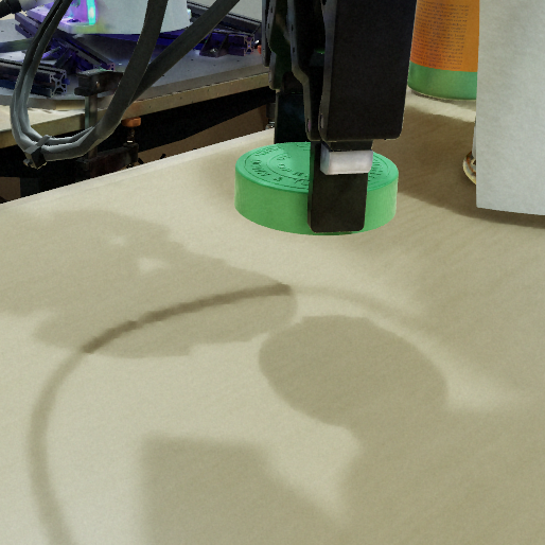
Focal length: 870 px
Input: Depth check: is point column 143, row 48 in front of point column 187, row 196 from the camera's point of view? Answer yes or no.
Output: yes
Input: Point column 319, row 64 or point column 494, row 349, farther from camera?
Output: Looks like point column 494, row 349.
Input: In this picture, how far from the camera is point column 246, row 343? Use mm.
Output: The depth is 391 mm.
